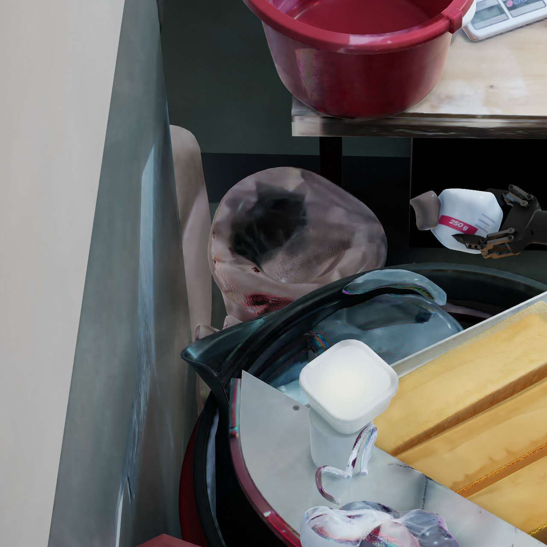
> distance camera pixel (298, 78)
about 3.36 m
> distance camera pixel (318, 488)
about 2.76 m
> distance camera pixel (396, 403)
about 3.10 m
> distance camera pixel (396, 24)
about 3.51 m
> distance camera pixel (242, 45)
about 4.74 m
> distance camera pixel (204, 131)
about 4.58 m
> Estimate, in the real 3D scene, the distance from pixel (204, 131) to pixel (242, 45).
about 0.28 m
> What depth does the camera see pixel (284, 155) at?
about 4.53 m
